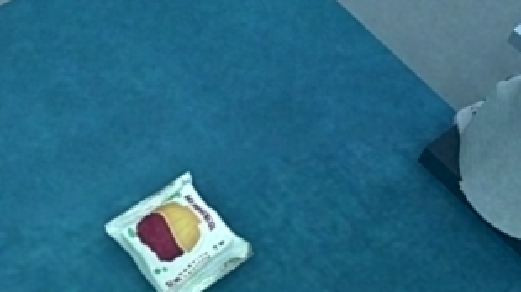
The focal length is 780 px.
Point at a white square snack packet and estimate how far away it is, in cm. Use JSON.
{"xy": [170, 240], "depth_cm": 70.4}
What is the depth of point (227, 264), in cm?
70.4
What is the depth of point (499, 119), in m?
0.702
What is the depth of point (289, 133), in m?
0.800
